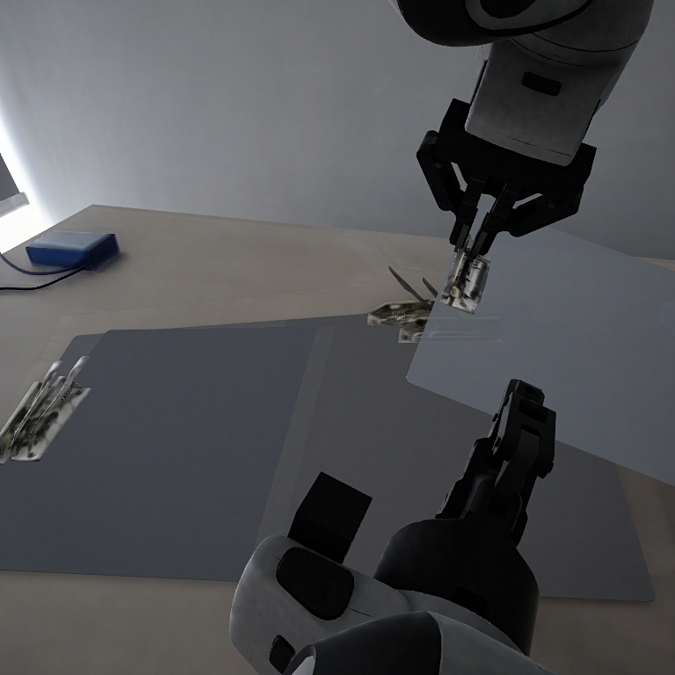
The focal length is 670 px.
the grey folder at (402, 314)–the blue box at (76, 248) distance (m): 0.452
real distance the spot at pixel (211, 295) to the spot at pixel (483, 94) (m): 0.480
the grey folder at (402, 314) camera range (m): 0.687
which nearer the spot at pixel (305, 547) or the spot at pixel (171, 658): spot at pixel (305, 547)
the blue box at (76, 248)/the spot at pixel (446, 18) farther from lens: blue box at (76, 248)
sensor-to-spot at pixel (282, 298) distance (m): 0.758
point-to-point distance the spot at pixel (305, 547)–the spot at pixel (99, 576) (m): 0.246
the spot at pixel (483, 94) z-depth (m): 0.368
